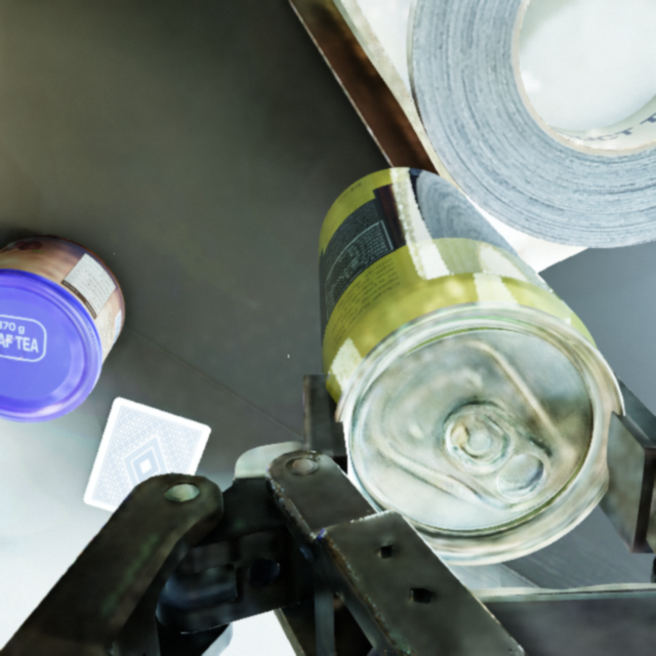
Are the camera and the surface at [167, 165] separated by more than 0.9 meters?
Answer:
Nope.
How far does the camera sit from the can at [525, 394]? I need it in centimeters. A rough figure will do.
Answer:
14 centimeters.
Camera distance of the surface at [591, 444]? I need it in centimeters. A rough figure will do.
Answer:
15 centimeters.
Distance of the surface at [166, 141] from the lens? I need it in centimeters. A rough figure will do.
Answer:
43 centimeters.
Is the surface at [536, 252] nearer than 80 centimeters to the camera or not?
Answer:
Yep.
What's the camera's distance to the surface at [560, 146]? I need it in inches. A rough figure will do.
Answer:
12 inches.
